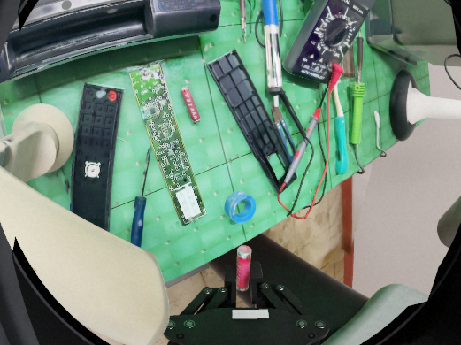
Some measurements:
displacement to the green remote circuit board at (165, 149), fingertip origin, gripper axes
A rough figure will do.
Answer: Left 8 cm; up 7 cm; forward 12 cm
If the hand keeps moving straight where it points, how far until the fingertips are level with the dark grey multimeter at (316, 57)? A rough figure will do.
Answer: 19 cm
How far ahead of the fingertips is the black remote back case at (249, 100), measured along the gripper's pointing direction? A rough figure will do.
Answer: 18 cm
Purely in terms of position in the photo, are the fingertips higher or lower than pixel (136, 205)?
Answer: Lower
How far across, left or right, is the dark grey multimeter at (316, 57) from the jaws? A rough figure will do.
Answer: Right 10 cm
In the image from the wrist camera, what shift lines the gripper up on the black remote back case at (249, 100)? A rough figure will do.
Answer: Right 1 cm; up 12 cm
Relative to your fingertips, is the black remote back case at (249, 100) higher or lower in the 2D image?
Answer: Higher
